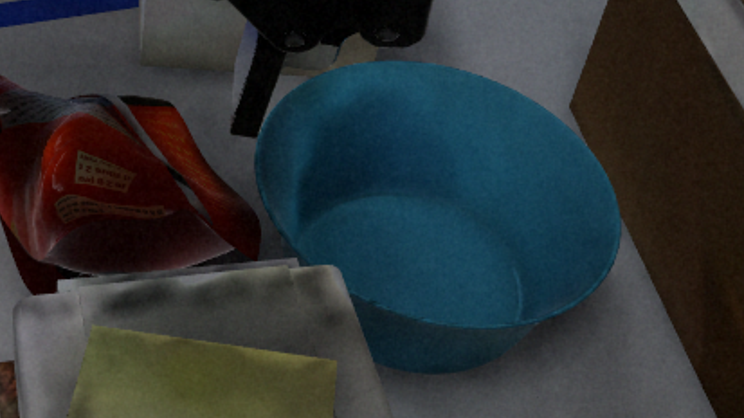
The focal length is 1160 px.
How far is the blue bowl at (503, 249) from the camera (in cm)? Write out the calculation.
Actual size: about 16.6 cm
Edges: (323, 72), (539, 322)
Apparent size = sqrt((539 - 323)^2 + (322 - 72)^2) = 330 px
Depth = focal length * actual size / apparent size = 1160 * 16.6 / 330 = 58.4 cm
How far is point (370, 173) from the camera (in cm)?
63.1
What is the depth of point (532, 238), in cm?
60.3
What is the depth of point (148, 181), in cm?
51.8
